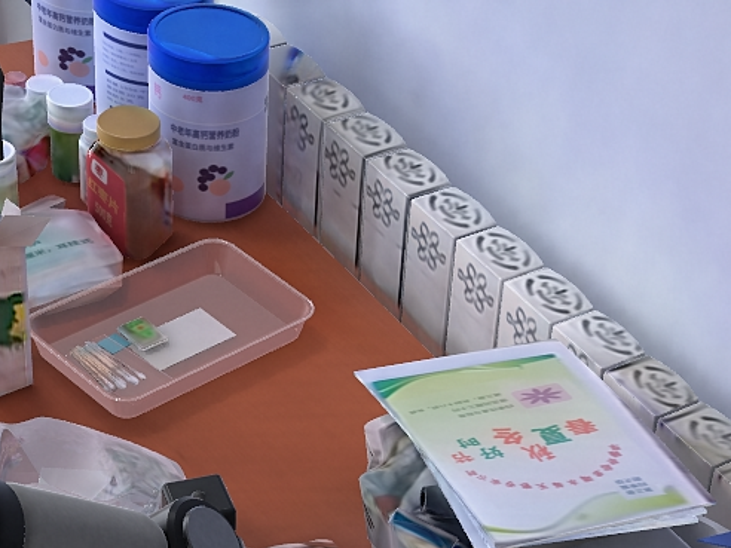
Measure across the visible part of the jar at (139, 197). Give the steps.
Physical size ≈ 8.6 cm
Endpoints: (88, 197), (171, 197)
Size in the image = 171 - 88 = 83 px
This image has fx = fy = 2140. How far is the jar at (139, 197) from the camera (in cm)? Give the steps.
Distance = focal length * physical size / size in the image = 2140 * 8.6 / 83 = 221.7 cm
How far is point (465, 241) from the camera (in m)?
2.165
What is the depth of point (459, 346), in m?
2.230
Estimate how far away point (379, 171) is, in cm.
224.5
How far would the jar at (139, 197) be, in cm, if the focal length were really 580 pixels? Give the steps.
Distance = focal length * physical size / size in the image = 580 * 8.6 / 83 = 60.1 cm
